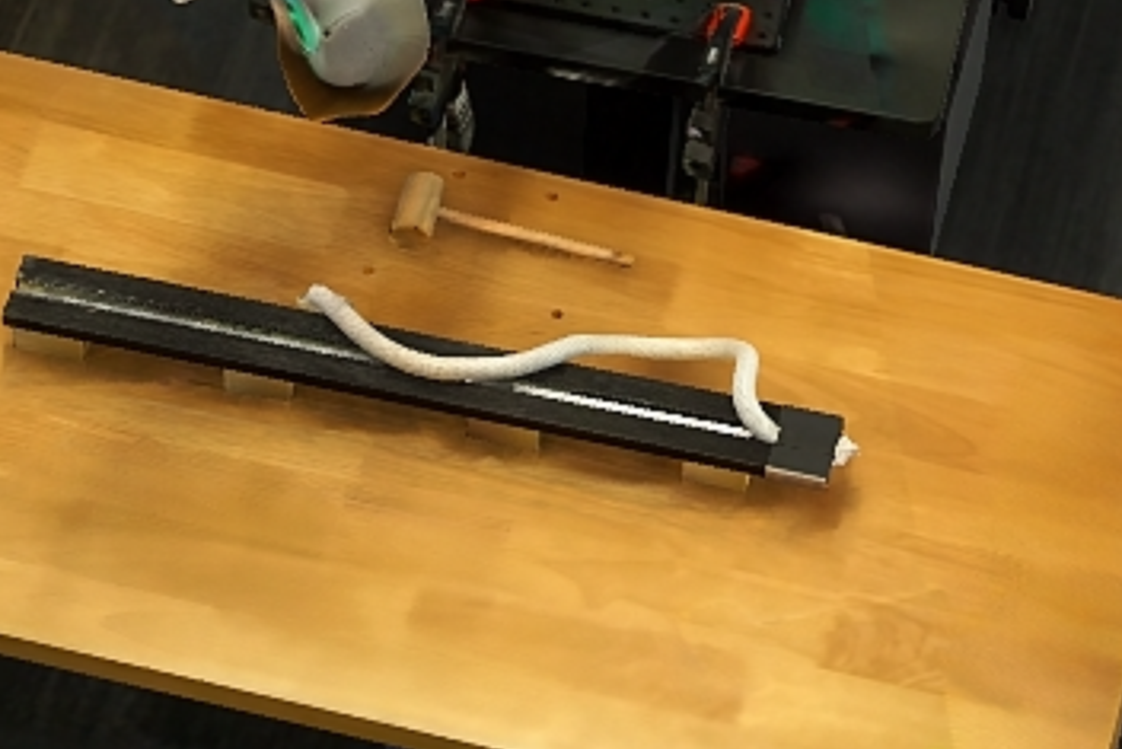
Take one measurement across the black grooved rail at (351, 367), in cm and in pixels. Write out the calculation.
Real size ≈ 67.7 cm
Endpoints: (9, 299), (844, 465)
Apparent size = sqrt((844 - 9)^2 + (465 - 299)^2) = 851 px
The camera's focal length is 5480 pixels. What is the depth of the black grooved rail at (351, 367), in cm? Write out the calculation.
Distance from the camera = focal length * real size / apparent size = 5480 * 67.7 / 851 = 436.0 cm
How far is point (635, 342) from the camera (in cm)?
438.2
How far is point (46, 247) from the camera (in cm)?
447.1
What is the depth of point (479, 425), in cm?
434.5
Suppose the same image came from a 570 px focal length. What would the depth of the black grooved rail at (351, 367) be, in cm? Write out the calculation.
Distance from the camera = focal length * real size / apparent size = 570 * 67.7 / 851 = 45.3 cm
